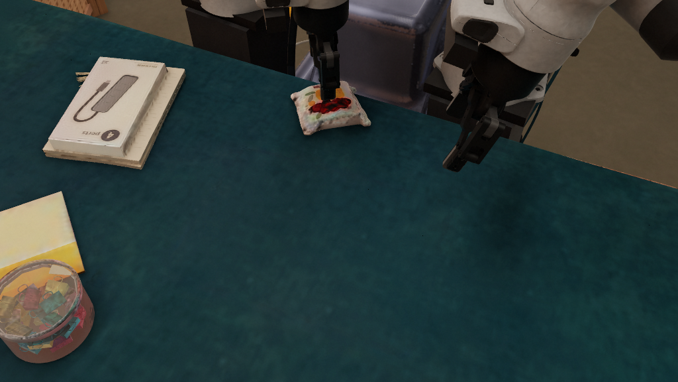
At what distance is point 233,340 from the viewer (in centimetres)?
72.7

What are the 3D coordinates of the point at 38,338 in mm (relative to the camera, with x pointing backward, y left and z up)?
(-667, 326, -160)

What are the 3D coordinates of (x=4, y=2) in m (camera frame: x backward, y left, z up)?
(-1.169, 0.635, 0.356)

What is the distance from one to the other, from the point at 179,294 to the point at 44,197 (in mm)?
260

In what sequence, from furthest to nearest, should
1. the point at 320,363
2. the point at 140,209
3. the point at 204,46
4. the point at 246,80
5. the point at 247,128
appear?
the point at 204,46 → the point at 246,80 → the point at 247,128 → the point at 140,209 → the point at 320,363

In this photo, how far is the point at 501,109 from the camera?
2.160 ft

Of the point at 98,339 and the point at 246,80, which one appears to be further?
the point at 246,80

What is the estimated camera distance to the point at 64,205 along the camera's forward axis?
851mm

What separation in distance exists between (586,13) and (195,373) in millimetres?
553

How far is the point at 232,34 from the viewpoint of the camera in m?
1.136

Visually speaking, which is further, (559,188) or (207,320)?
(559,188)

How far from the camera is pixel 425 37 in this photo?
1.097 meters

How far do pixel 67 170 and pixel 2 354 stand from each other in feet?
0.933

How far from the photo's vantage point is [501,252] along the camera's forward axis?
2.641ft

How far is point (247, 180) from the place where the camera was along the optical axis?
0.886 m

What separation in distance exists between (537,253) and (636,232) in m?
0.144

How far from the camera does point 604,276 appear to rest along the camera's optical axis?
78.1 centimetres
